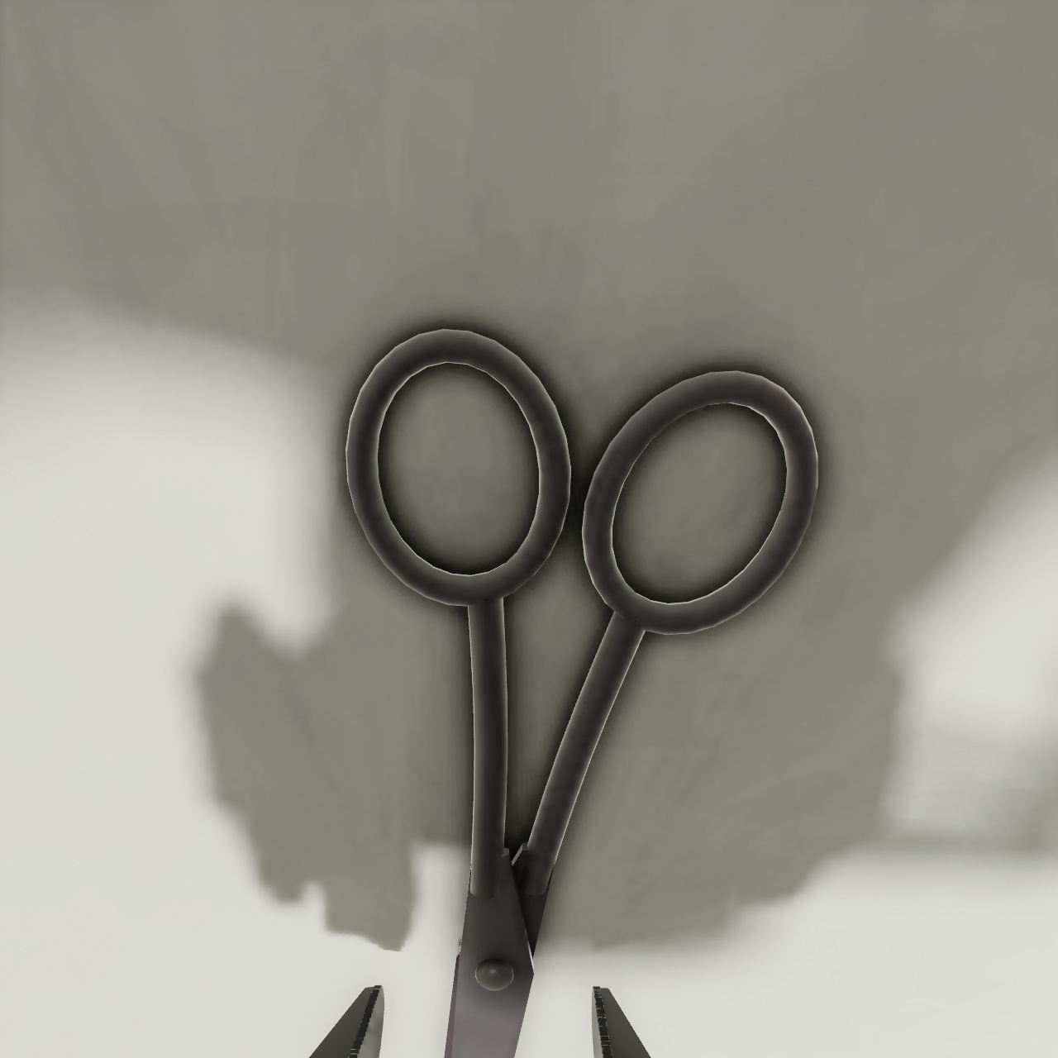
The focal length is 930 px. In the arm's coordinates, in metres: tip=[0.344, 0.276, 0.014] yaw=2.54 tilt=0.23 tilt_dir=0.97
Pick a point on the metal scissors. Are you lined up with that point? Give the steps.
Metal scissors: pixel (509, 949)
Where the gripper would land: (488, 974)
Error right in the picture ≈ 0.003 m
Error up in the picture ≈ 0.003 m
Picture right, in the arm's axes = (cos(yaw), sin(yaw)) = (cos(2.54), sin(2.54)) = (-0.824, 0.566)
Picture up, in the arm's axes = (-sin(yaw), cos(yaw)) = (-0.566, -0.824)
Move = error right × picture right + error up × picture up = 0.003 × (-0.824, 0.566) + 0.003 × (-0.566, -0.824) = (-0.004, -0.001) m
Target = tip + move = (0.344, 0.276) + (-0.004, -0.001) = (0.340, 0.275) m
Length of the move = √((-0.004)² + (-0.001)²) = 0.004 m
Lined up (within 0.02 m)? 0.004 < 0.02, so yes
